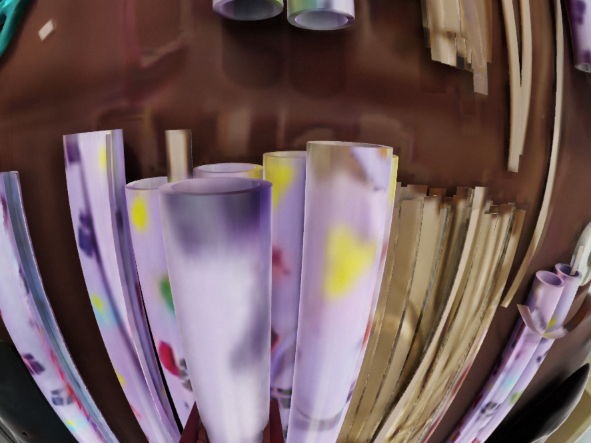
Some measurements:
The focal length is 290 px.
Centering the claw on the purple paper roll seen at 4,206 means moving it 14.4 cm to the left and 9.4 cm up.
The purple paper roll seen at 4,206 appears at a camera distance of 12.6 cm.
